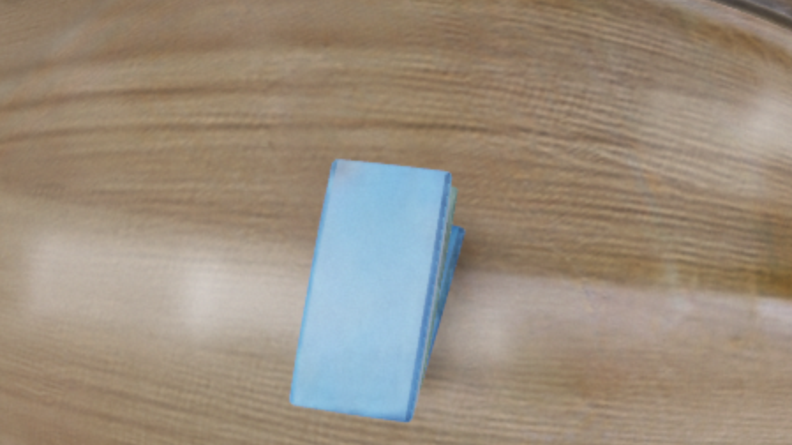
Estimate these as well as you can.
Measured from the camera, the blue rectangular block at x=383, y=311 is 11 cm away.
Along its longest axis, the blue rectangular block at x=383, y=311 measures 6 cm.
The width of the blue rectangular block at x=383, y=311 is 3 cm.
